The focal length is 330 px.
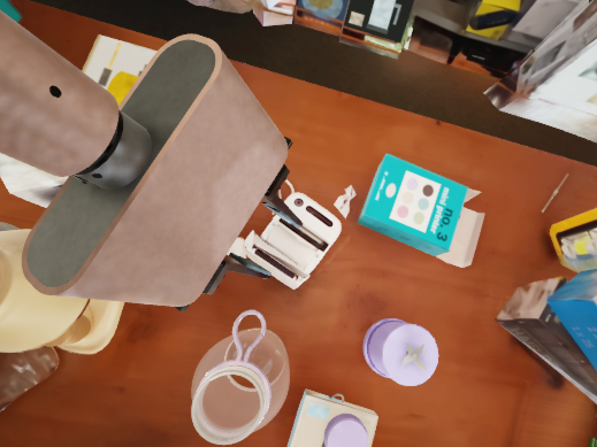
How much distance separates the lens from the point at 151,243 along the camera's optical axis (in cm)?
18.4

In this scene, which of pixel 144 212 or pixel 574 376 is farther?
pixel 574 376

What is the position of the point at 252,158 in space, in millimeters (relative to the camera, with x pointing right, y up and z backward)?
(-26, 39, -215)

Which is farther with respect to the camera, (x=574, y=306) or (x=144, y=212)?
(x=574, y=306)

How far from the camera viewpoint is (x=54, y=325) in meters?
0.300

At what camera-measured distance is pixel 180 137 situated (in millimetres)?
171

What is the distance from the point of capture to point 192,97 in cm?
17.4

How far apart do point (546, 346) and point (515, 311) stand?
0.181ft

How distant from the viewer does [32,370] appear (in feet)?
1.301

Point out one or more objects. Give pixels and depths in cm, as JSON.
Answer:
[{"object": "open teal box", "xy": [451, 236], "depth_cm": 41.2}, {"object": "clear plastic bottle", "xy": [213, 385], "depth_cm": 33.5}]

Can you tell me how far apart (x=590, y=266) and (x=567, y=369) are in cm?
14.5

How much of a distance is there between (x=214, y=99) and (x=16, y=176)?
12.80 inches

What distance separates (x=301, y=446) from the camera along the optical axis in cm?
36.4

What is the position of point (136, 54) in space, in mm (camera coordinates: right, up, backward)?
(-201, 214, -478)

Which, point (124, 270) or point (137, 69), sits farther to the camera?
point (137, 69)

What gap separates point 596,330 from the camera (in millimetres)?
302

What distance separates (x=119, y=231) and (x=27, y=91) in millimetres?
63

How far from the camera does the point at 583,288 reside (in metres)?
0.316
